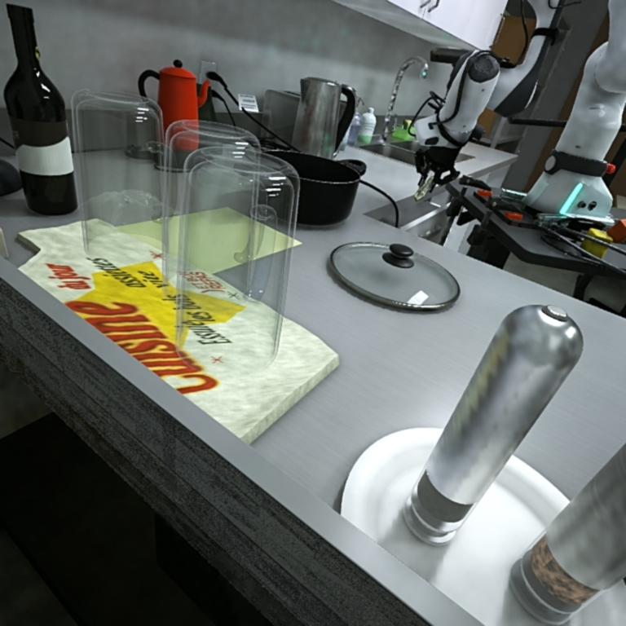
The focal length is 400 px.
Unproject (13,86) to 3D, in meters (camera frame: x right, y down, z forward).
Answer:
(-0.433, -0.327, 0.579)

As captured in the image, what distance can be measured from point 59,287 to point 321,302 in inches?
13.83

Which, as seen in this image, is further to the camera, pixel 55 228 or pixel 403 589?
pixel 55 228

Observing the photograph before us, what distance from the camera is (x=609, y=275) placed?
0.86m

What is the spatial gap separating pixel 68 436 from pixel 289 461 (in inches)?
46.20

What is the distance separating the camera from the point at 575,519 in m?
0.26

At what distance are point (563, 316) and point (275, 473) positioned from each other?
0.19m

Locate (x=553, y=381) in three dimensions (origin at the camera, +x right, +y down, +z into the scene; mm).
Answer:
(136, 39, 227)

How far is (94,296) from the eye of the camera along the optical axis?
19.91 inches

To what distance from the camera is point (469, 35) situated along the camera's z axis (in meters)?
1.90

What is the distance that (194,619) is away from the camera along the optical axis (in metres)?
0.92

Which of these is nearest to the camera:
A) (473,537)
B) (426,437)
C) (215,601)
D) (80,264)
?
(473,537)

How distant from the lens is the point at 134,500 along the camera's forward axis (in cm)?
111.9

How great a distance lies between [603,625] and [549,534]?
0.268ft

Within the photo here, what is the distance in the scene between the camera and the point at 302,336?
516 millimetres

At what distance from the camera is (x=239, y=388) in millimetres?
423

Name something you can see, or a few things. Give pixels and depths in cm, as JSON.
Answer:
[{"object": "steel kettle", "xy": [320, 93], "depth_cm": 118.0}, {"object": "dark wine bottle", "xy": [31, 113], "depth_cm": 59.3}, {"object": "clear container", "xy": [130, 200], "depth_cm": 53.7}]

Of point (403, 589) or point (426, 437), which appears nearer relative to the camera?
point (403, 589)
